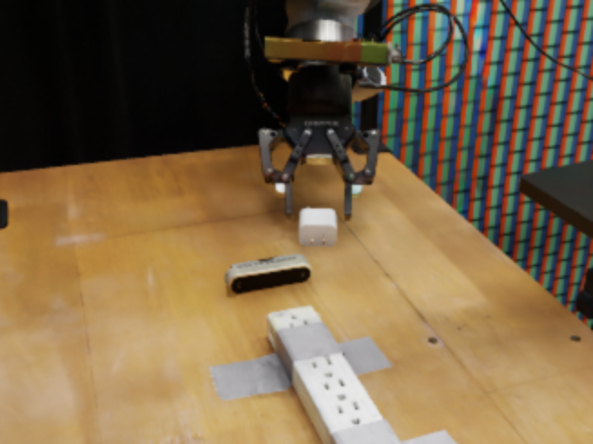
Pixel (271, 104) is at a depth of 112.8 cm.
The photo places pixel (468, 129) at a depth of 138.2 cm.
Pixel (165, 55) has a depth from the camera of 105.0 cm.
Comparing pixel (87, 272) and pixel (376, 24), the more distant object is pixel (376, 24).
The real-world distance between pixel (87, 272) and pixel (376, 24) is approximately 50.2 cm.
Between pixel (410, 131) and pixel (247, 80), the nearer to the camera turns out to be pixel (247, 80).
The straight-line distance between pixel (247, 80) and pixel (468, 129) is 48.7 cm.
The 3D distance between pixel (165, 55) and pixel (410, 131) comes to 49.3 cm.
